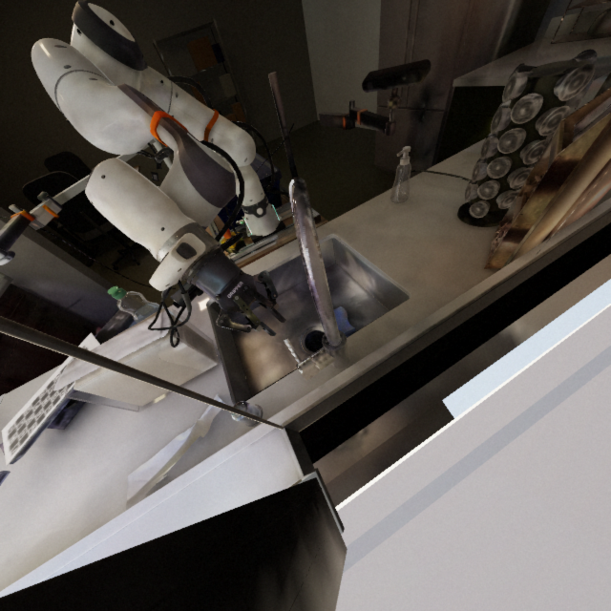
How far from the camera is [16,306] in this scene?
4.273 feet

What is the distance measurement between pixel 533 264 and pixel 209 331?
86.3 centimetres

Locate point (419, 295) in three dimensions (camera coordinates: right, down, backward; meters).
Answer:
(0.320, -0.028, -0.573)

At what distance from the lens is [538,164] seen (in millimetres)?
483

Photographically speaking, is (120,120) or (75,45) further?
(75,45)

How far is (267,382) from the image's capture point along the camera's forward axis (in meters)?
0.691

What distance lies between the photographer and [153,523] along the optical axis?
0.324m

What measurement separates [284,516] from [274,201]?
1182 millimetres

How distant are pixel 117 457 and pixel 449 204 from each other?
1.279m

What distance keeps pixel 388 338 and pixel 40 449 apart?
98.1cm

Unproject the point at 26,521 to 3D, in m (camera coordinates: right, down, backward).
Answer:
(-0.627, 0.486, -0.459)

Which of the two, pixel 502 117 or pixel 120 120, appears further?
pixel 502 117

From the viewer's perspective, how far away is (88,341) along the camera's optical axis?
647mm

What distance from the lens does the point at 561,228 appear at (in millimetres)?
481

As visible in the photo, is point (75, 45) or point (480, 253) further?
point (480, 253)

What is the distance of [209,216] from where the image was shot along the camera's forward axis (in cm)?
38.3

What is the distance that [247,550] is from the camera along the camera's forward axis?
0.445 ft
